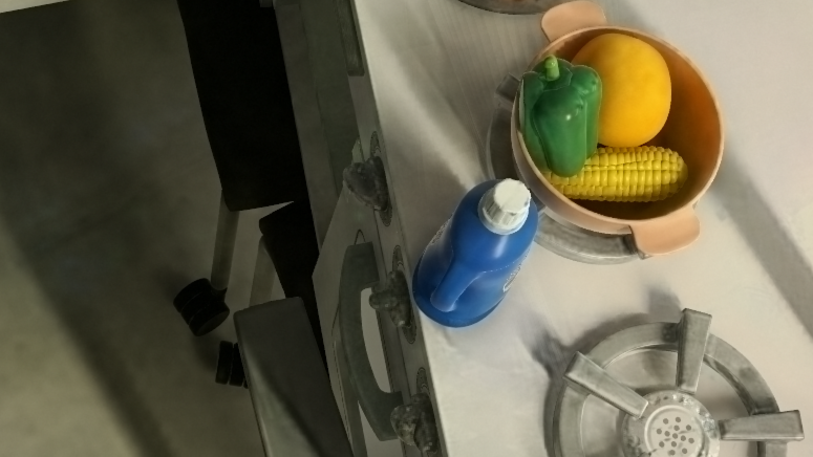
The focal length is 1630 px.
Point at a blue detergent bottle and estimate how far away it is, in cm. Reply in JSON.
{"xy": [448, 273], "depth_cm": 84.6}
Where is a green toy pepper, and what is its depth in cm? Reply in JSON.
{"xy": [565, 132], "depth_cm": 86.6}
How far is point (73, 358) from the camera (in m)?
1.758
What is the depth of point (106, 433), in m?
1.731
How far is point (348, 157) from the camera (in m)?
1.242
